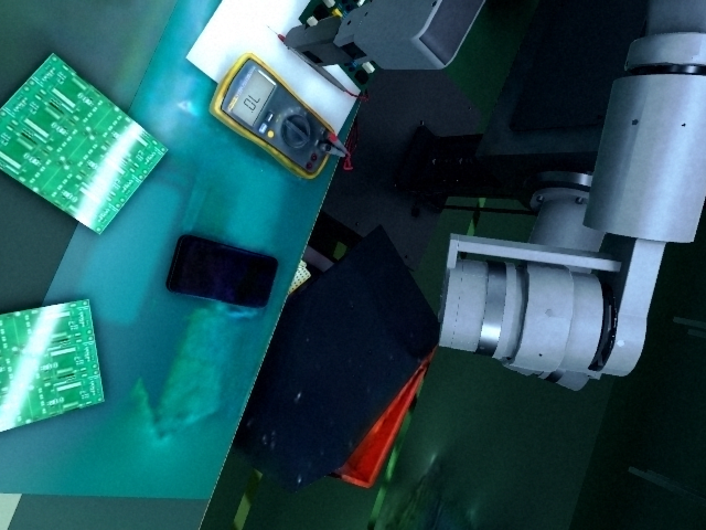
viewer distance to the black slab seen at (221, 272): 65.1 cm
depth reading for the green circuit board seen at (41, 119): 50.5 cm
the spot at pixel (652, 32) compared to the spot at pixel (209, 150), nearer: the spot at pixel (652, 32)
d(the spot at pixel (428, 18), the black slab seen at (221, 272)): 40.4 cm
